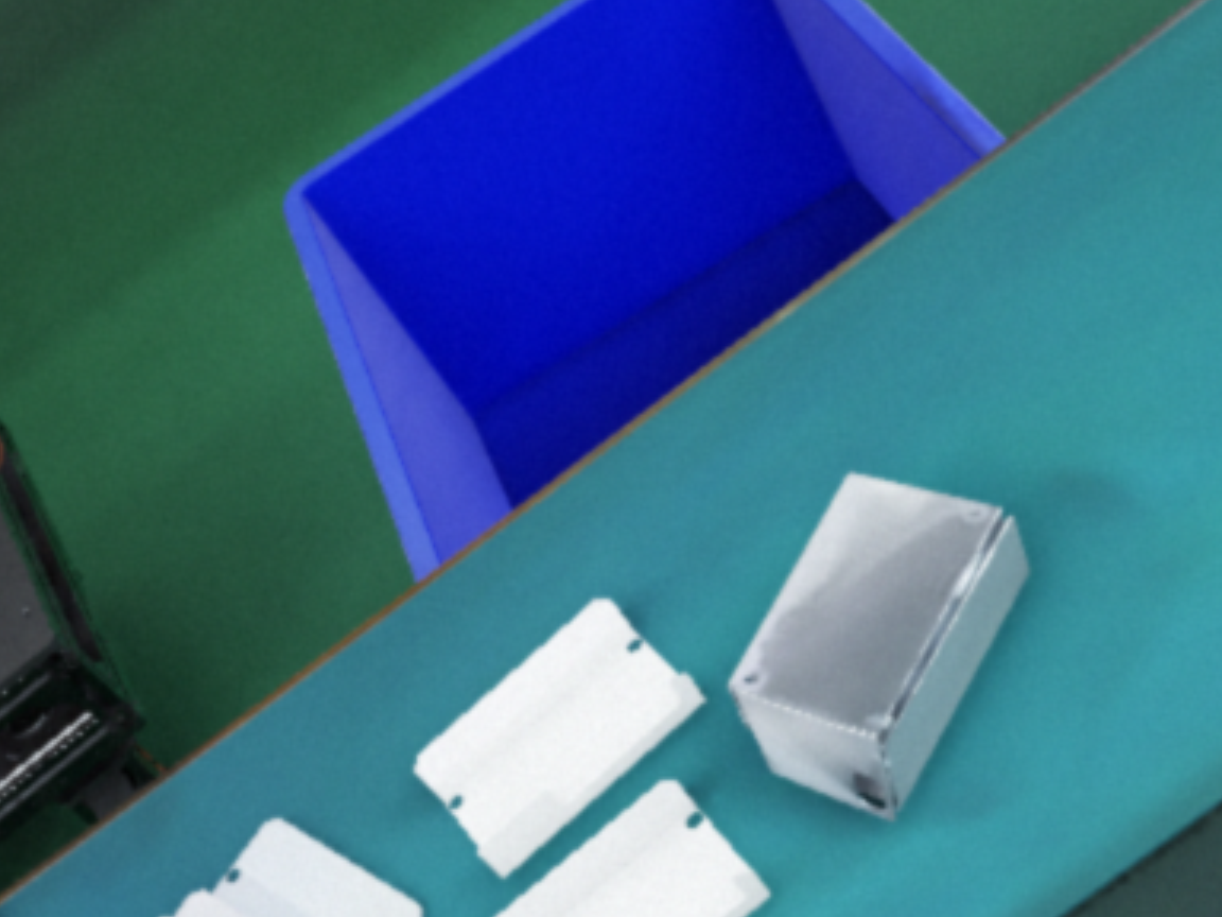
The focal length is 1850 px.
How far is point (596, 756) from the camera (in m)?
0.69
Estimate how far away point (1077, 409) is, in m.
0.68
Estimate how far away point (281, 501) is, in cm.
214.5
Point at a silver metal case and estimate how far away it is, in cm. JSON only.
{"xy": [867, 622], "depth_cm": 61.5}
